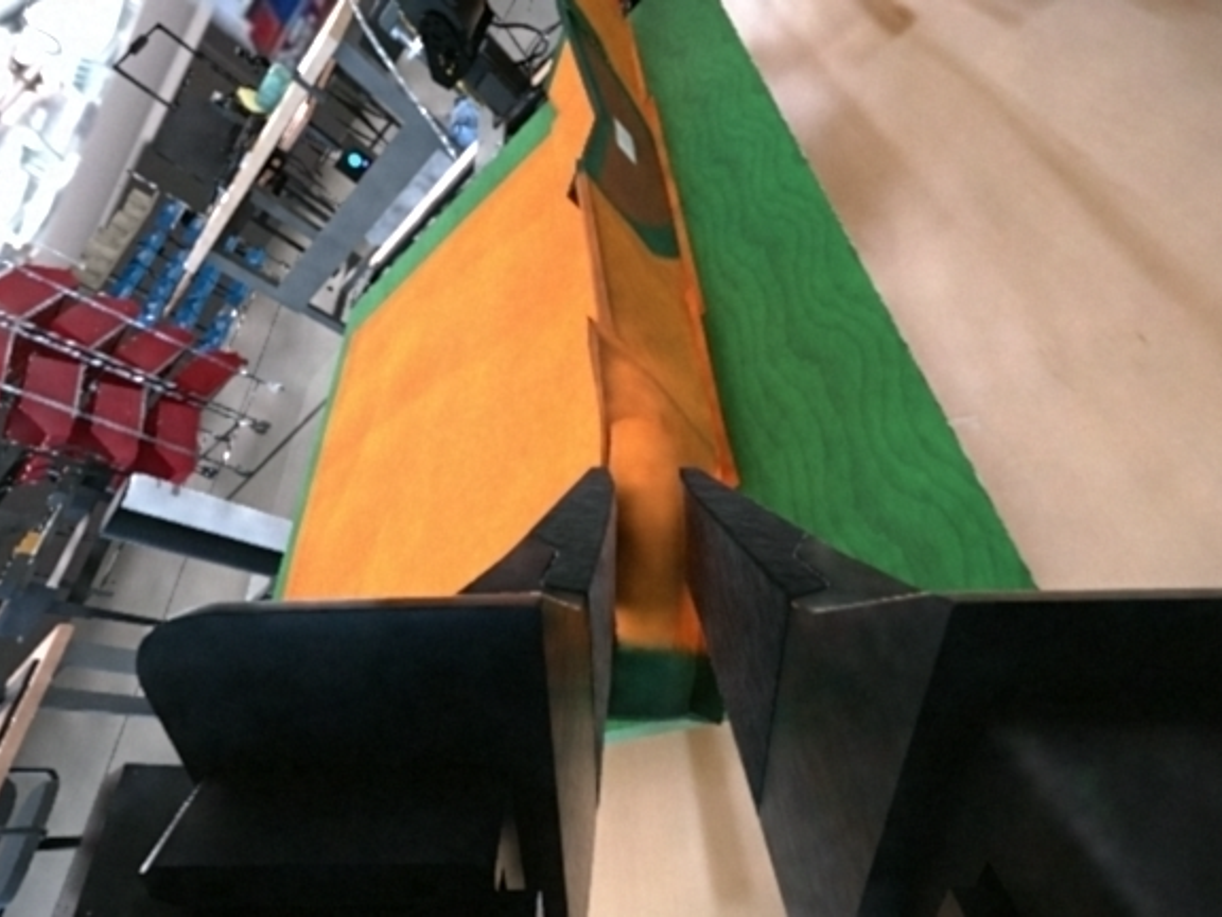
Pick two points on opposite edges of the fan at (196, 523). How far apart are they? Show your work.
Actual size ≈ 15.8 cm
Opposite edges: (188, 557), (204, 494)
Size in the image = sqrt((204 - 188)^2 + (557 - 494)^2) = 65 px
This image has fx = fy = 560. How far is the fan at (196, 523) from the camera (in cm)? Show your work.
Depth = focal length * actual size / size in the image = 560 * 15.8 / 65 = 136.1 cm
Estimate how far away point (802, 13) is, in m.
0.395
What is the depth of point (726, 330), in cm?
21.1
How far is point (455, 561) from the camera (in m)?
0.264
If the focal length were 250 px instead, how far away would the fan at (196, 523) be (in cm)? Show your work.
Depth = focal length * actual size / size in the image = 250 * 15.8 / 65 = 60.8 cm
